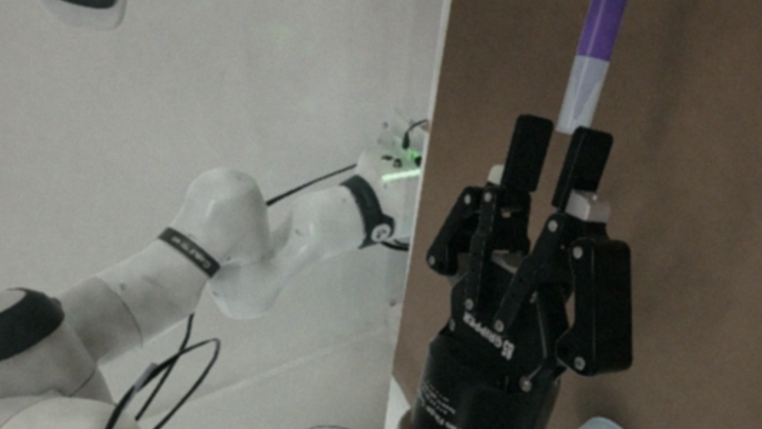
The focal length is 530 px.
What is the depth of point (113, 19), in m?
0.166
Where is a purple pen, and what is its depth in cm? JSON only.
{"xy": [605, 22], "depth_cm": 23.0}
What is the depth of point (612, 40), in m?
0.234
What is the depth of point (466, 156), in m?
0.645
